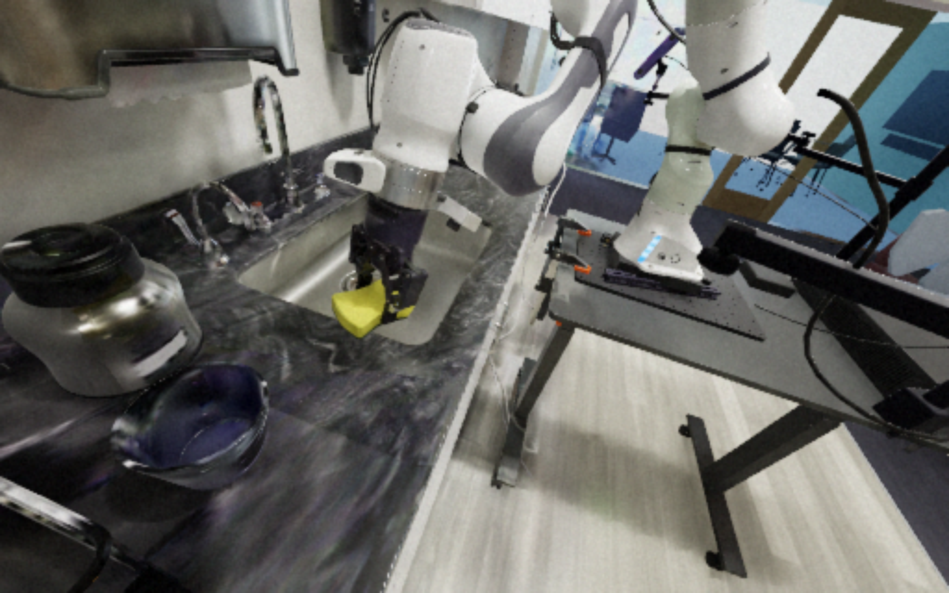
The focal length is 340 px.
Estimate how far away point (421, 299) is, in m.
0.878
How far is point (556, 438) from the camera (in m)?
1.448
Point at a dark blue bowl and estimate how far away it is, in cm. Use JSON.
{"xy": [195, 434], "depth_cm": 40.1}
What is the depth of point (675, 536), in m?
1.234
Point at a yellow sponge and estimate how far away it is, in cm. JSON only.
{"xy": [364, 315], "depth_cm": 46.0}
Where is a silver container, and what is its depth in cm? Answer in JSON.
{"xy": [88, 277], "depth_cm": 35.3}
